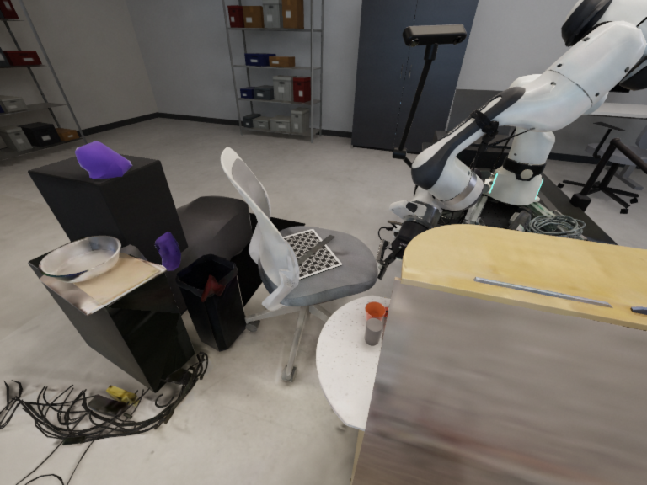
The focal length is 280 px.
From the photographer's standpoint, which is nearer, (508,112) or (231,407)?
(508,112)

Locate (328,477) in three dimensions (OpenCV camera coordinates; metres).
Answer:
(0.019, 0.806, 0.950)

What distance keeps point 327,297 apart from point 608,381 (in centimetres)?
79.7

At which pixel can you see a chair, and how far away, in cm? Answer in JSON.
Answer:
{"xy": [344, 278], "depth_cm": 111.4}

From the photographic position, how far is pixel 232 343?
136.5cm

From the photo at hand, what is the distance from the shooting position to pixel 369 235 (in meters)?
2.172

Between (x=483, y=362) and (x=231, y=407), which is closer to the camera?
(x=483, y=362)

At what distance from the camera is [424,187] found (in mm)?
649

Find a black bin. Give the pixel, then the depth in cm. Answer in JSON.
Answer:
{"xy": [210, 320], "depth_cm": 119.1}

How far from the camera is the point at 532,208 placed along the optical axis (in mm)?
986

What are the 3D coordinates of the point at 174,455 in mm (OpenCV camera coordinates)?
(-531, 763, 992)

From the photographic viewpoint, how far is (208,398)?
115.3cm

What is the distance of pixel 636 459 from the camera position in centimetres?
38.9

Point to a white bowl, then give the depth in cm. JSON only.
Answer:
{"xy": [82, 253], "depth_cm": 105.0}

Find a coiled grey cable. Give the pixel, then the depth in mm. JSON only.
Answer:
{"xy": [578, 232], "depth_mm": 807}

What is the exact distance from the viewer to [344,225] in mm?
2287

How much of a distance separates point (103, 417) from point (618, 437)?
1.505 meters

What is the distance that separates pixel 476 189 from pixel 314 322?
3.555 feet

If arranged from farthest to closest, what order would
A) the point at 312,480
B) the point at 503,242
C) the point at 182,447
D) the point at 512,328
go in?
1. the point at 182,447
2. the point at 312,480
3. the point at 503,242
4. the point at 512,328

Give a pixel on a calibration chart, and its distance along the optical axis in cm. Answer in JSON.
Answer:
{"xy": [316, 264], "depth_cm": 115.9}

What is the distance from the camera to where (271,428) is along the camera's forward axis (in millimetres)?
1070

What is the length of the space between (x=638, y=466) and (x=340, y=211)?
7.143ft
